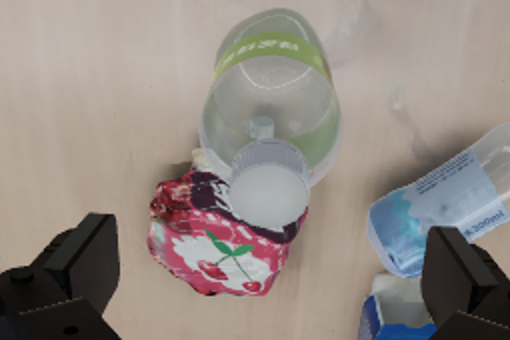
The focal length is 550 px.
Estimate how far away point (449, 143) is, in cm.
37.2
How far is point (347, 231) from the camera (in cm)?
40.8
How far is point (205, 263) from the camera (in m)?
0.39
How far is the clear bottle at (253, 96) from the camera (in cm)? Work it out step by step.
Physical size ≈ 5.7 cm
Edge pixels: (206, 95), (337, 98)
Apparent size = √((337 - 206)² + (98 - 95)²) = 131 px
Depth = focal length × physical size / apparent size = 550 × 5.7 / 131 = 23.9 cm
